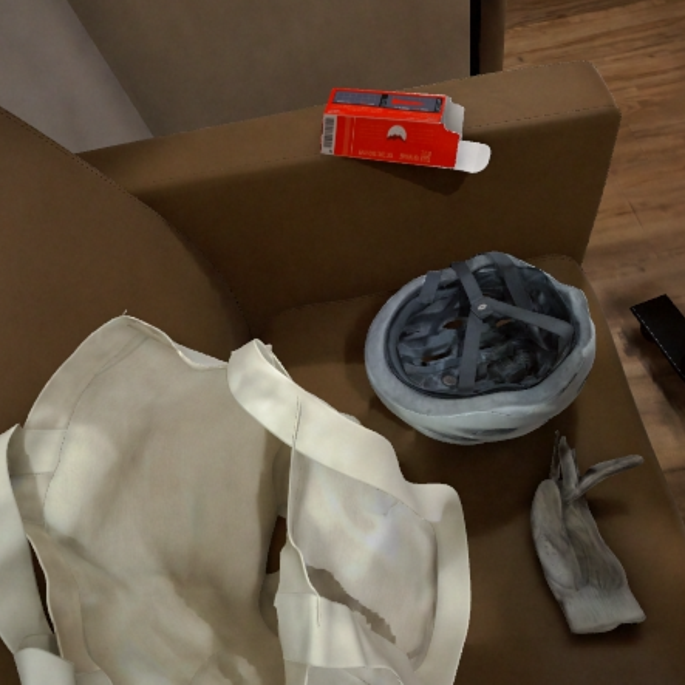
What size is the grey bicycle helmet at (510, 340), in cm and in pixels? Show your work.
Physical size ≈ 24.6 cm
Edges: (372, 389), (588, 313)
Size in the image = √((588 - 372)² + (389 - 313)²) = 229 px
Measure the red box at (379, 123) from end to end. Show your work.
Physical size ≈ 15.0 cm
Edges: (323, 116), (462, 134)
Size in the image = √((462 - 323)² + (134 - 116)²) = 140 px
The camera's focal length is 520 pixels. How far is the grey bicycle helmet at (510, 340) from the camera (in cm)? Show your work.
Depth = focal length × physical size / size in the image = 520 × 24.6 / 229 = 55.9 cm
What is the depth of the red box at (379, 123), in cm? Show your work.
Depth = focal length × physical size / size in the image = 520 × 15.0 / 140 = 55.7 cm
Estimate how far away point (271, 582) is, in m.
0.588
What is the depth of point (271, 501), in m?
0.615
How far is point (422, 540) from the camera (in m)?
0.464
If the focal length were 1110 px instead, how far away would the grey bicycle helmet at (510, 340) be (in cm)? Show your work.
Depth = focal length × physical size / size in the image = 1110 × 24.6 / 229 = 119.2 cm
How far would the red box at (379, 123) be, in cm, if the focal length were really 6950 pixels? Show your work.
Depth = focal length × physical size / size in the image = 6950 × 15.0 / 140 = 744.6 cm
